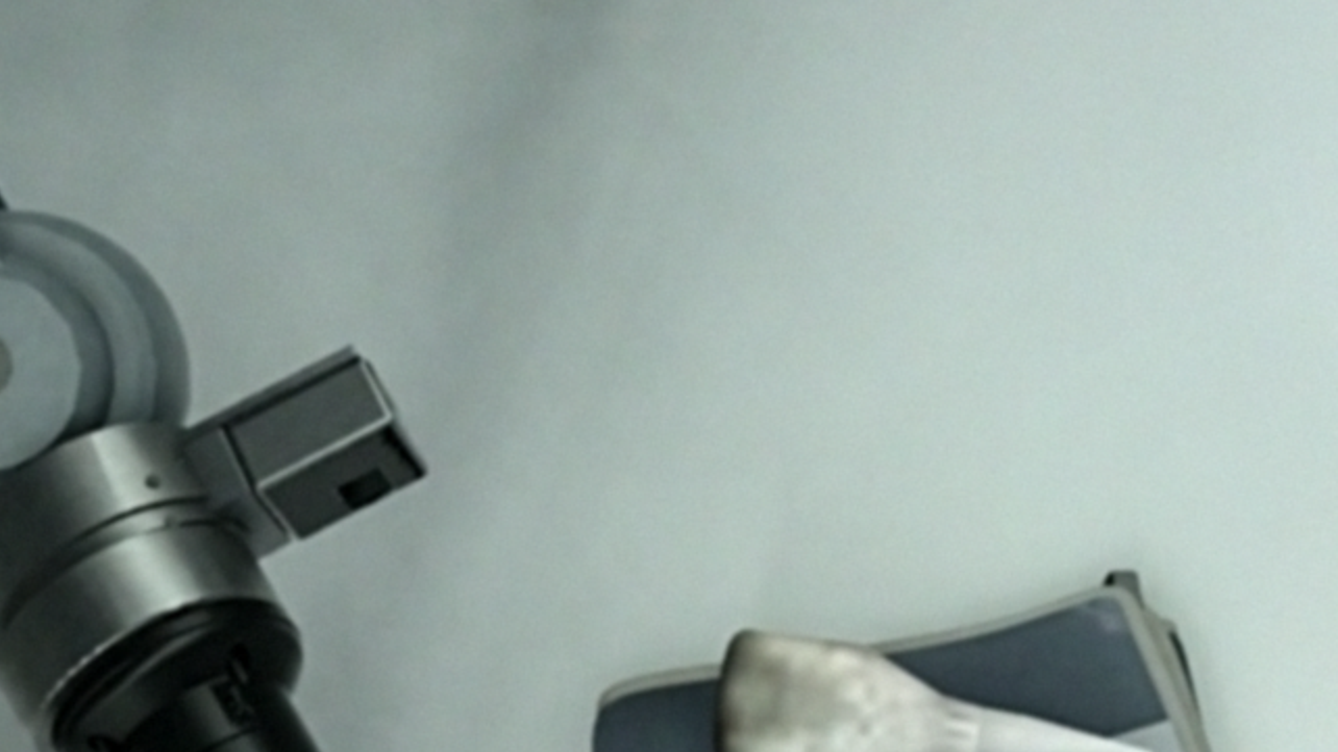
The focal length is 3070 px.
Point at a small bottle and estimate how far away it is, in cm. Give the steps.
Location: (832, 717)
Opposite edges: (716, 697), (977, 734)
Size in the image = sqrt((977 - 716)^2 + (734 - 697)^2) = 264 px
Physical size: about 7.7 cm
Distance from the camera = focal length * physical size / size in the image = 3070 * 7.7 / 264 = 89.5 cm
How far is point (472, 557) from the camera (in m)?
1.02
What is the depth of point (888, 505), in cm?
101.0
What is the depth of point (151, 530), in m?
0.79
